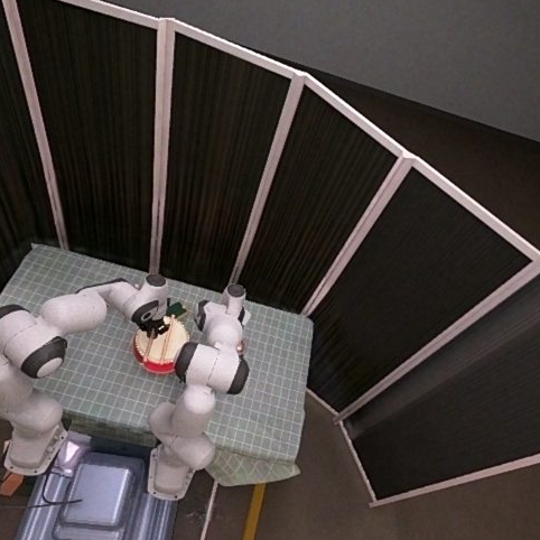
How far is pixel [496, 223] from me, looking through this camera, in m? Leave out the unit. 1.30
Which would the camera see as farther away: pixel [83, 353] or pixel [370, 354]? pixel [370, 354]
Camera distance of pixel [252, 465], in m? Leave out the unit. 1.73
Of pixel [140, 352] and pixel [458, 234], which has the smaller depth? pixel [458, 234]
